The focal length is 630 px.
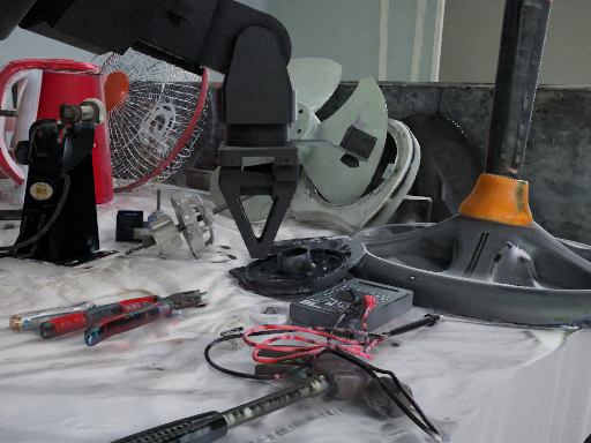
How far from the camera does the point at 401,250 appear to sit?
2.691ft

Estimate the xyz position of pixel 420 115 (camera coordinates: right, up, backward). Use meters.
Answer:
(0.210, 0.177, -1.062)

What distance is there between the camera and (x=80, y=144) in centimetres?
75.1

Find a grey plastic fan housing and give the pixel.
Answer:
(311, 202)

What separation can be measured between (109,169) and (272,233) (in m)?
0.66

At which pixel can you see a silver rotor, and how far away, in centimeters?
(197, 245), 78.6 centimeters

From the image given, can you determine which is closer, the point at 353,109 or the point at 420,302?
the point at 420,302

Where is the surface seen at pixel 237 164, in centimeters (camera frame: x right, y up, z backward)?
(-4.7, 4.6, -51.3)

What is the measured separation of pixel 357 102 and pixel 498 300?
0.52 m

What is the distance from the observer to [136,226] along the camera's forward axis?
88.2 cm

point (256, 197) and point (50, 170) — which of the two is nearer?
point (50, 170)

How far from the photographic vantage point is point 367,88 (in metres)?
1.07

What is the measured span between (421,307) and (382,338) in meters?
0.13

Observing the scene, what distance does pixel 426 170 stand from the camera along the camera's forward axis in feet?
3.49

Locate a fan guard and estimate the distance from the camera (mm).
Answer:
(182, 141), 1208 mm

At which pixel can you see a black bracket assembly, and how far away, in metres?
(67, 231), 0.754 metres

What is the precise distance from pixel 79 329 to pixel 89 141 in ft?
0.98

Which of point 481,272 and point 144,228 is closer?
point 481,272

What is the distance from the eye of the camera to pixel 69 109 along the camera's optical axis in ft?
2.51

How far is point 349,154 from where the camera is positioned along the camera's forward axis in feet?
1.83

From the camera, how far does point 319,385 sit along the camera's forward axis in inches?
16.93
